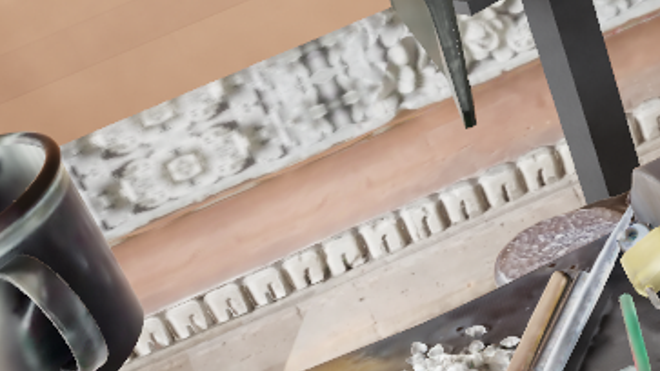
The spot at [650, 284] — depth, in millimeters? Number only. -> 400
The spot at [77, 257] — depth, in millimeters? Number only. -> 311
The spot at [610, 250] — depth, in millimeters? Number only. -> 433
The spot at [457, 357] — depth, in millimeters? Number only. -> 419
